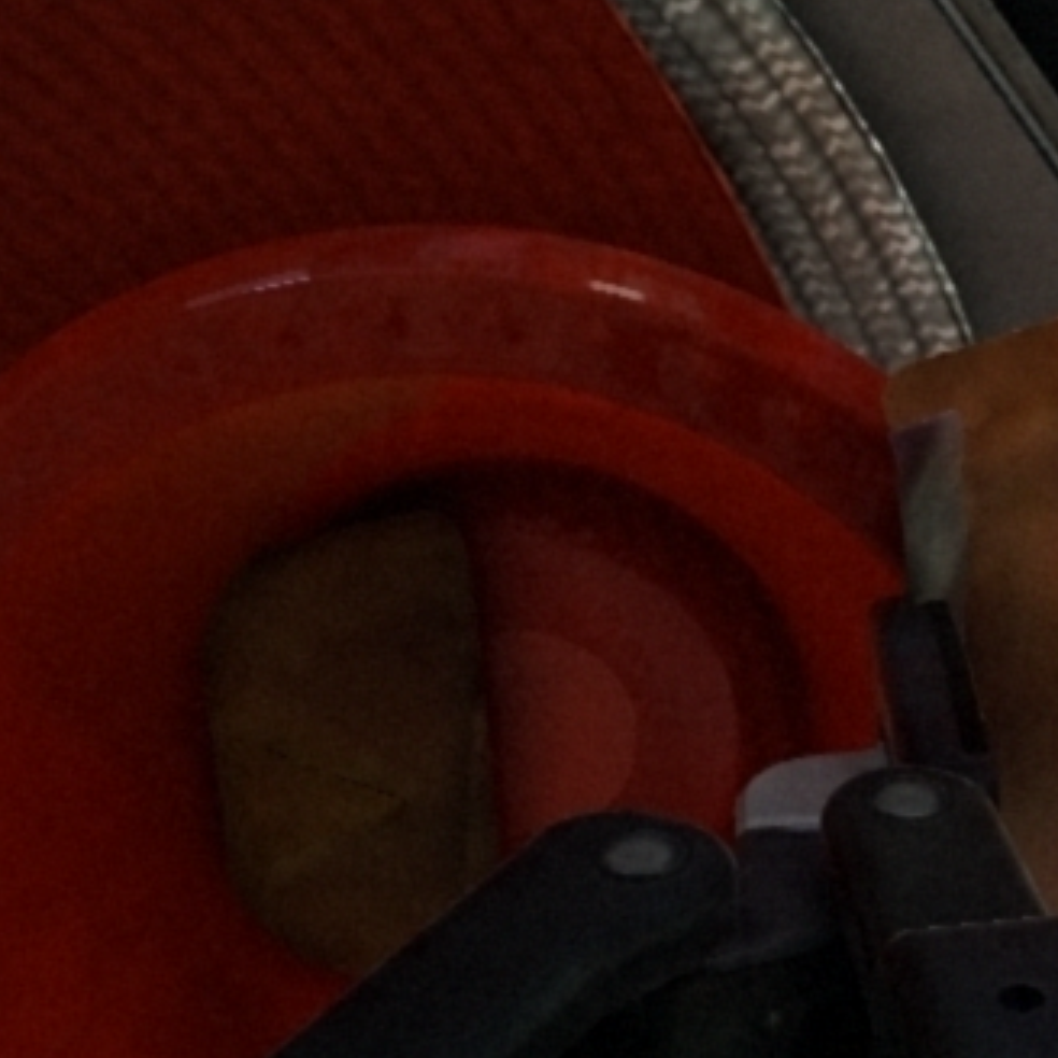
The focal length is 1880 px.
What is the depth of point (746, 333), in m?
0.18
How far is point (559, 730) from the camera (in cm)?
24.9
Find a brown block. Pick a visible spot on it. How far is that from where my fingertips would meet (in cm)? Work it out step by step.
Where the fingertips would meet: pixel (1035, 707), depth ≈ 17.4 cm
Brown block: pixel (375, 769), depth ≈ 24.2 cm
Ahead = object depth - fingertip depth = 24.2 - 17.4 = 6.8 cm
Right of the fingertips ≈ -7.3 cm
Down from the fingertips ≈ 1.4 cm
Distance = √(ahead² + right² + down²) = √(6.8² + (-7.3)² + 1.4²) = 10.1 cm
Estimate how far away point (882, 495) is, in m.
0.18
